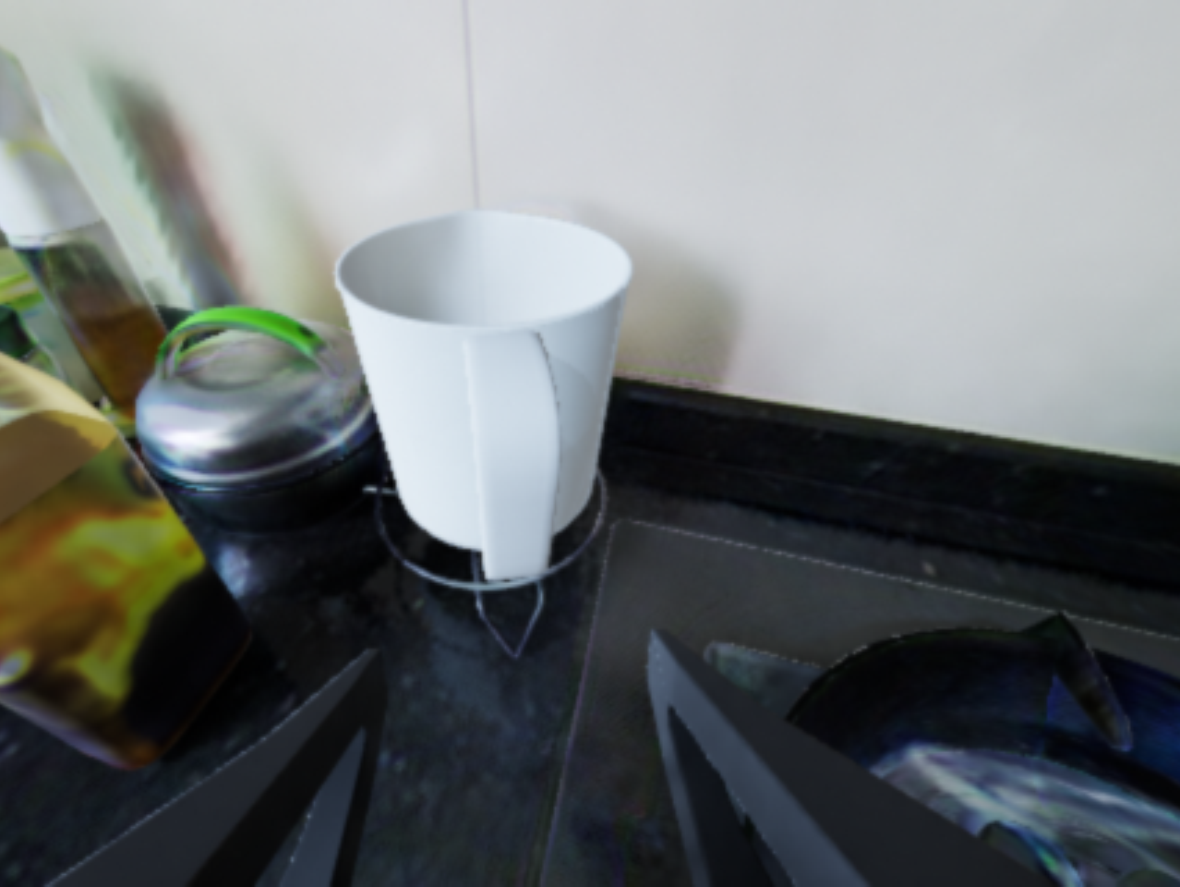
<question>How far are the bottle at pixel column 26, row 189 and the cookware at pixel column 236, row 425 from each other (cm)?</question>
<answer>19 cm</answer>
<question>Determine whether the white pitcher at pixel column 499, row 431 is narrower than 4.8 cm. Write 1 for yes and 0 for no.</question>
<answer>0</answer>
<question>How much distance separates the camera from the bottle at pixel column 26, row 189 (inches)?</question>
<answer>11 in</answer>
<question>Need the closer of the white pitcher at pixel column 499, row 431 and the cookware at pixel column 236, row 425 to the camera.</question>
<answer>The white pitcher</answer>
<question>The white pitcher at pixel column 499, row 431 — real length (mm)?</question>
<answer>171 mm</answer>
